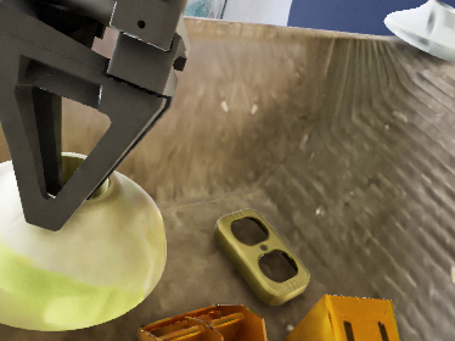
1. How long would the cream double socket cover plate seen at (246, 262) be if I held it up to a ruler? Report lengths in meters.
0.086 m.
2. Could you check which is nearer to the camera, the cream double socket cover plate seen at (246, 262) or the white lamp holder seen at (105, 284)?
The white lamp holder.
